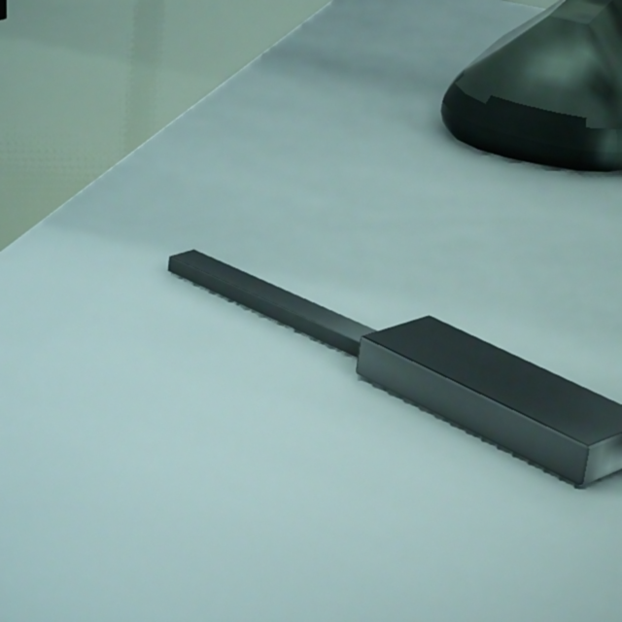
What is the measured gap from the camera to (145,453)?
445 millimetres

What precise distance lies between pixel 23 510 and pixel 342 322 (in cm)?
11.7

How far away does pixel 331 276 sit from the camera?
0.548 meters

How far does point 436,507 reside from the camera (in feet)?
1.437

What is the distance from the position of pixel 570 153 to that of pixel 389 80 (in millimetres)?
93

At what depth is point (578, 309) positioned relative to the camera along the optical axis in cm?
54.7

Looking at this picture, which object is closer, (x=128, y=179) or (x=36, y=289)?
(x=36, y=289)

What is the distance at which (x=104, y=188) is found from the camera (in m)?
0.588

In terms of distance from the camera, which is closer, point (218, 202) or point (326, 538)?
point (326, 538)

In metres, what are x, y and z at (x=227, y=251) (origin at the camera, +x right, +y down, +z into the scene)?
(-0.021, -0.015, 0.555)

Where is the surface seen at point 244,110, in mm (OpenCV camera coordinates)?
(-20, -62, 666)

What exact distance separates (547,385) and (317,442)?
0.054 m

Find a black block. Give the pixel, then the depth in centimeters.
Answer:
(542, 430), 45.6 centimeters

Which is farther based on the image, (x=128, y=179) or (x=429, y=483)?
(x=128, y=179)

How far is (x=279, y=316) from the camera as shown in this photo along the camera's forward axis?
1.687ft

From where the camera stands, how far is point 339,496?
43.8 centimetres

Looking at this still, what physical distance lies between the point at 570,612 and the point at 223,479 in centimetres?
7.7

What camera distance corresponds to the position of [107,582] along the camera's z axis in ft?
1.297
